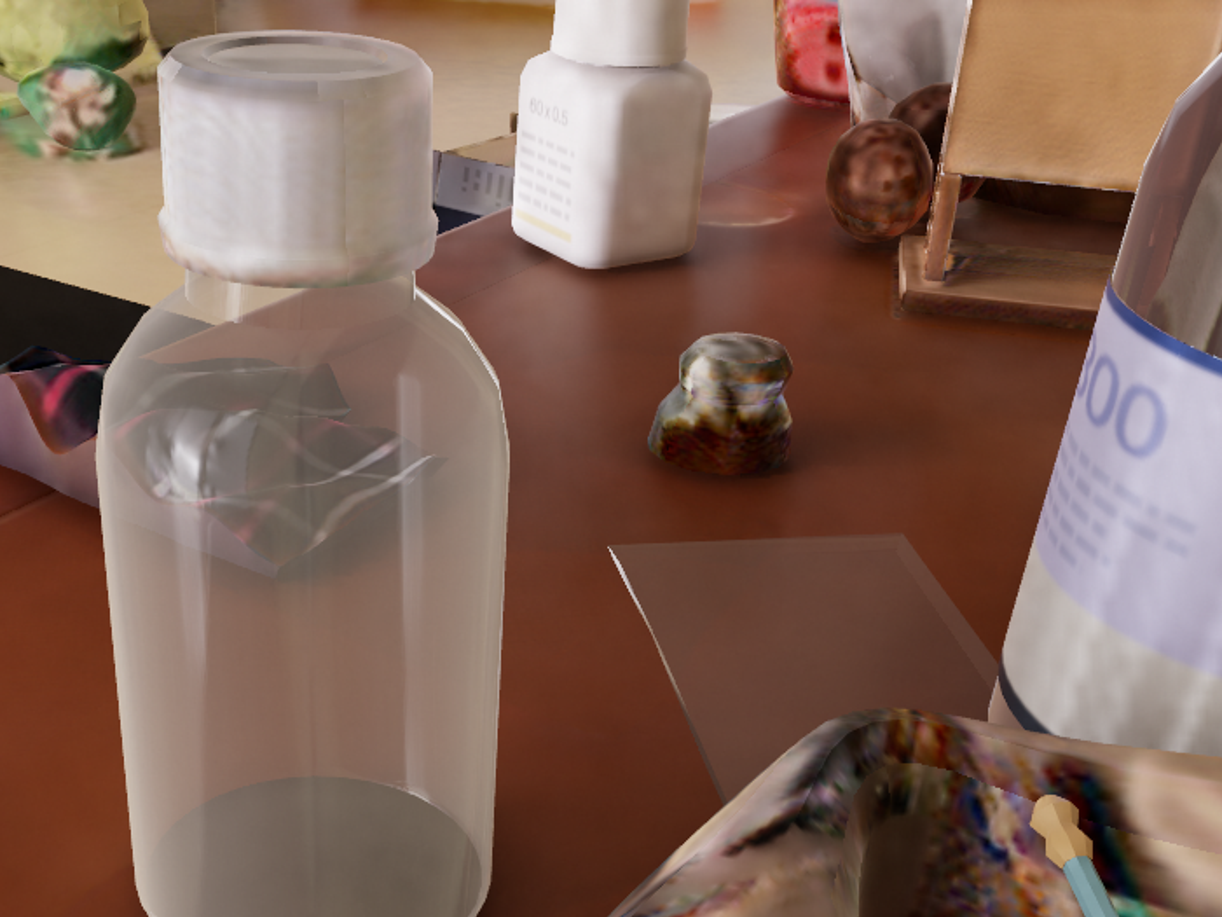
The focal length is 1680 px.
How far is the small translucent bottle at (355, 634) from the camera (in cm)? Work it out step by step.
Actual size ≈ 4.4 cm
Edge pixels: (111, 633), (500, 635)
Size in the image = √((500 - 111)² + (635 - 633)²) = 389 px
Distance from the camera = focal length · actual size / size in the image = 1680 · 4.4 / 389 = 19.0 cm
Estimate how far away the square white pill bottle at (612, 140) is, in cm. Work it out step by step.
Actual size ≈ 5.1 cm
Edge pixels: (604, 268), (617, 66)
Size in the image = √((617 - 604)² + (268 - 66)²) = 202 px
Distance from the camera = focal length · actual size / size in the image = 1680 · 5.1 / 202 = 42.4 cm
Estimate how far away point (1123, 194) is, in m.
0.515
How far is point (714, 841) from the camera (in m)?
0.164
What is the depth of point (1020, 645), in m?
0.238
